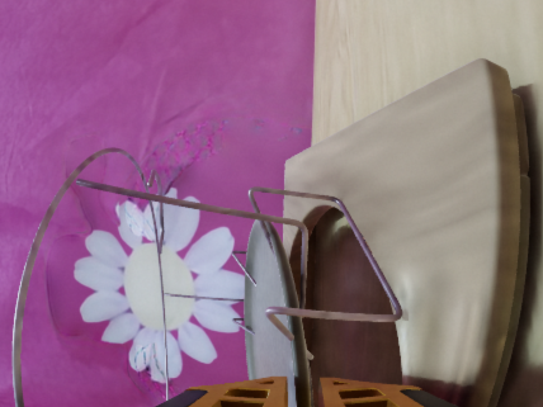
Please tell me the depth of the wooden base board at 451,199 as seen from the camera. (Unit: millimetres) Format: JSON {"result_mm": 68}
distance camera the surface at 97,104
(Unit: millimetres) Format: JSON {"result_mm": 242}
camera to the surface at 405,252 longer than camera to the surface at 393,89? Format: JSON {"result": false}
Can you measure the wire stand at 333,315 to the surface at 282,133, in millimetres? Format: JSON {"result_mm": 219}
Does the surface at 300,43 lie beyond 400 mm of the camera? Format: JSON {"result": false}
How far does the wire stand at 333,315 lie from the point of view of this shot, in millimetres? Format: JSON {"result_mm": 81}
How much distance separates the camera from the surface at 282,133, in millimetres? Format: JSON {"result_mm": 277}
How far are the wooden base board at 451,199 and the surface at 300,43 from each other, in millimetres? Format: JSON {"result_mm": 264}
